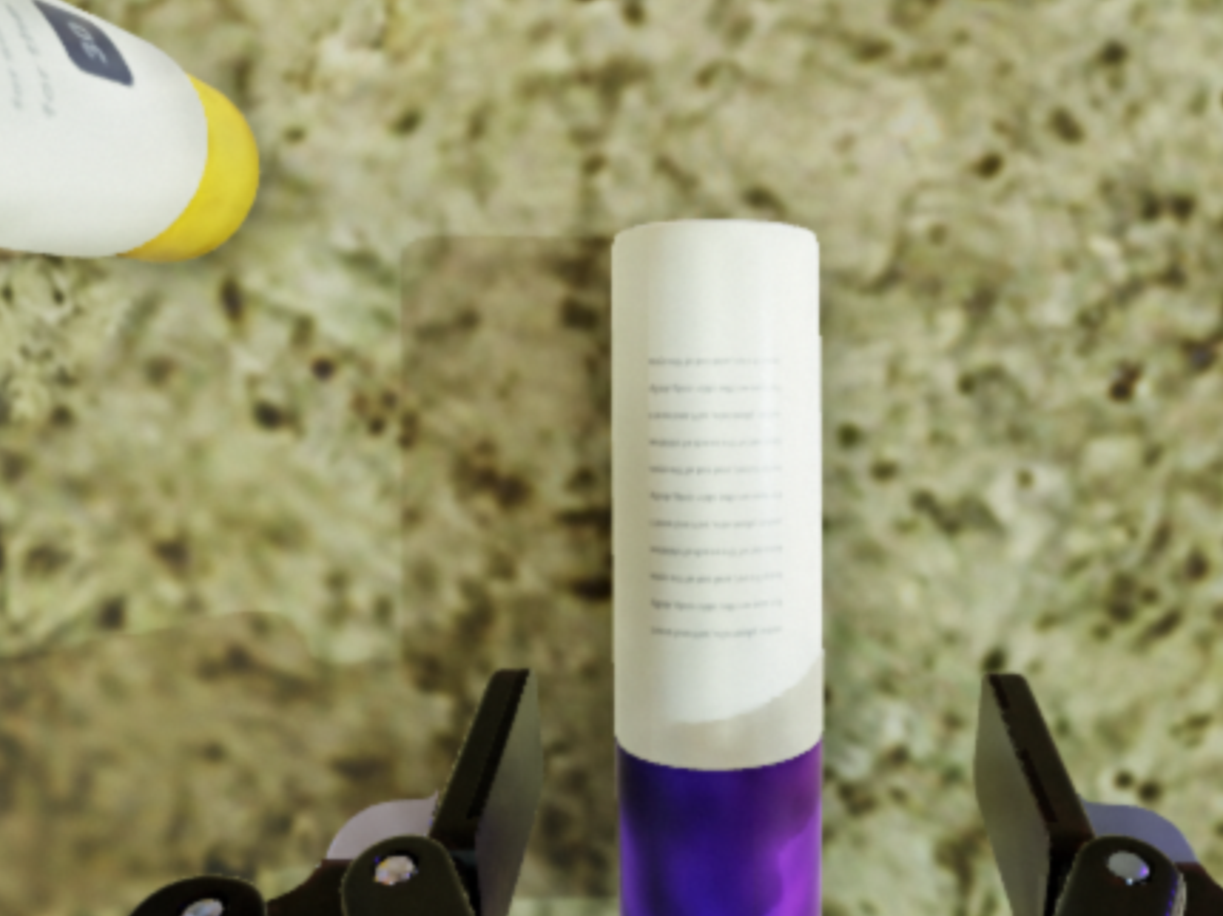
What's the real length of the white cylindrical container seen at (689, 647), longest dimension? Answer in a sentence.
Based on the photo, the length of the white cylindrical container seen at (689, 647) is estimated at 0.084 m.
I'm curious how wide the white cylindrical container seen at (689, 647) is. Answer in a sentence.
In reality, the white cylindrical container seen at (689, 647) is 0.034 m wide.
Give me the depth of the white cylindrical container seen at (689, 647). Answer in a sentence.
In this image, the depth of the white cylindrical container seen at (689, 647) is roughly 0.161 m.
